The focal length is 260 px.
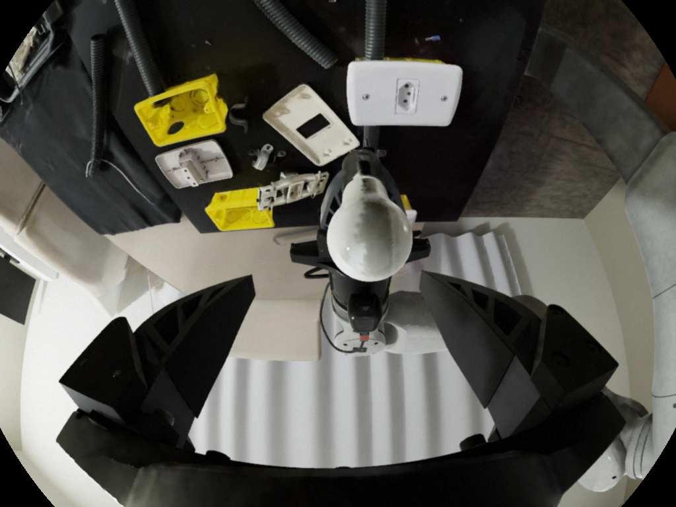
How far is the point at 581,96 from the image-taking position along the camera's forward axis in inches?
8.45

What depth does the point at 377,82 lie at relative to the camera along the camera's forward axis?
21.3 cm

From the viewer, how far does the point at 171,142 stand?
0.873ft

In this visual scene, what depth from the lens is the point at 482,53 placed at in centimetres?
20.7

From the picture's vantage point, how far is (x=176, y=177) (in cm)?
36.7

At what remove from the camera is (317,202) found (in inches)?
18.03

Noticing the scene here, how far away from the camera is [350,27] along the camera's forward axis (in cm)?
19.7

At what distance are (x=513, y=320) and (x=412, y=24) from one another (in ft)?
0.933

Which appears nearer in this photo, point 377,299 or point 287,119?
point 377,299

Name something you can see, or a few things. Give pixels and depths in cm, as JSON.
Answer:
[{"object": "long black conduit", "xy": [100, 114], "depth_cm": 21.8}, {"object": "cream cover plate", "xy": [335, 142], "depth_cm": 33.9}, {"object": "white outlet cover", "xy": [195, 156], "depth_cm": 33.0}, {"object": "light bulb", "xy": [378, 224], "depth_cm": 15.2}, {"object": "yellow wall box", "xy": [195, 108], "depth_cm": 26.8}]

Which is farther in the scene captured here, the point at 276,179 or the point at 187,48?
the point at 276,179

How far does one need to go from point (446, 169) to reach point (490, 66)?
7.35 inches

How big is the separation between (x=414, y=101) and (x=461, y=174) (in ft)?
0.678

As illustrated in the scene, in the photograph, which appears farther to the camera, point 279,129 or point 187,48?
point 279,129

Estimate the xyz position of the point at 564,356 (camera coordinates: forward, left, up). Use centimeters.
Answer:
(4.5, -5.6, -2.6)

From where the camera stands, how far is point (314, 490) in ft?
0.051

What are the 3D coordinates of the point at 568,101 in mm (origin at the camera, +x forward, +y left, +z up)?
(246, -363, 239)

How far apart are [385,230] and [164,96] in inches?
10.88
